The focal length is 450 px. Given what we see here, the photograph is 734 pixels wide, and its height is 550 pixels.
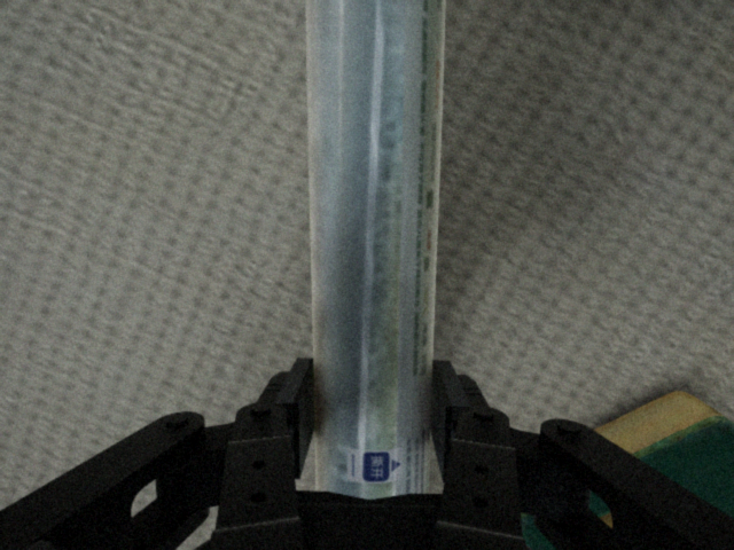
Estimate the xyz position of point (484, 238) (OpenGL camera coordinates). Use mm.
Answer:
(57, 18, -216)

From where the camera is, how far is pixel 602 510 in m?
0.20

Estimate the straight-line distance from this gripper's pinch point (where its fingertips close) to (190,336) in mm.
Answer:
122

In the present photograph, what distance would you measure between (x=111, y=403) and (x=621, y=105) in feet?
0.96

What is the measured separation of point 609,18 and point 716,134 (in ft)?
0.24

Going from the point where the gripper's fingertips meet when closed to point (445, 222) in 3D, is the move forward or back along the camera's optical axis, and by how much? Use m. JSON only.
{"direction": "forward", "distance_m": 0.066}

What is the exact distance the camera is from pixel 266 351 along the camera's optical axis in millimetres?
229

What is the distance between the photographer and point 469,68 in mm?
203

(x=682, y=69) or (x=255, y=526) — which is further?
(x=682, y=69)

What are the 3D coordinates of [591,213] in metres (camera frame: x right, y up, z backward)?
(0.107, 0.029, -0.213)

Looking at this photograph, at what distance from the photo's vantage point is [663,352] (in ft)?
0.74

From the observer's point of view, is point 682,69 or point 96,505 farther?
point 682,69

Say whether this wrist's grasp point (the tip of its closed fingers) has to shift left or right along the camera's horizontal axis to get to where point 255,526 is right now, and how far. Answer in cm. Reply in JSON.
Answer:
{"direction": "left", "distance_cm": 1.8}

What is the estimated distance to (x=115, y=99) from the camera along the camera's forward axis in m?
0.21

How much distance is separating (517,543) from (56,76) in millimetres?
258

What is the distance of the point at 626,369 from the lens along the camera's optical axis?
0.23 meters

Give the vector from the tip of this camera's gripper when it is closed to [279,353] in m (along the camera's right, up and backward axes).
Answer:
(-0.047, -0.001, -0.080)

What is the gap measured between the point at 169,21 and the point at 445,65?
12.8 cm

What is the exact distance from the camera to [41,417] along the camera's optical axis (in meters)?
0.24

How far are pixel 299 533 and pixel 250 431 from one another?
0.144 ft

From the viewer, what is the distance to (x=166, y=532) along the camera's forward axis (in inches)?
3.80

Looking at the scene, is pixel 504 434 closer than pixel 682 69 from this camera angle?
Yes

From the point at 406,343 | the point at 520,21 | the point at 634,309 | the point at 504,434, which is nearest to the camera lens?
the point at 504,434

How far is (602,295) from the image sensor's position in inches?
8.66

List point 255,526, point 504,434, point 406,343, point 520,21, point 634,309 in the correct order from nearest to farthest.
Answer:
point 255,526 < point 504,434 < point 406,343 < point 520,21 < point 634,309

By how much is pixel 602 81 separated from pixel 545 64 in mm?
27

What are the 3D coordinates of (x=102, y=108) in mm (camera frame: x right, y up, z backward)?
(-125, 79, -211)
